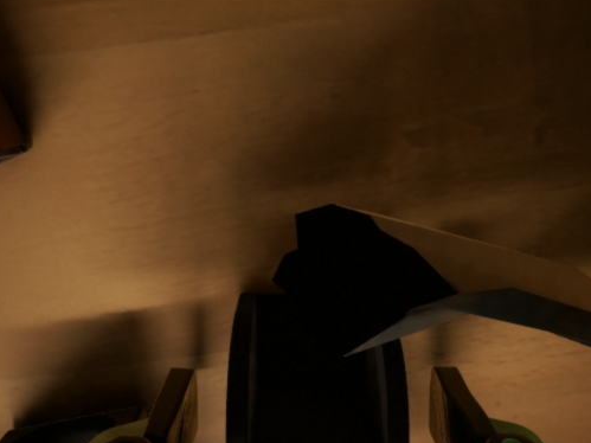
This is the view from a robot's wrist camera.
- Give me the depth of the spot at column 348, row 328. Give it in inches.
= 0.8
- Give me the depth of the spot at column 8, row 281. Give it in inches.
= 6.9
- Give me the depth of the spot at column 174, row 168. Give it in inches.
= 6.7
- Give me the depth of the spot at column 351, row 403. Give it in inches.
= 6.8
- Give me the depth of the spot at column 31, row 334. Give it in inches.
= 7.1
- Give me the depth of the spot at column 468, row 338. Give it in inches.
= 7.2
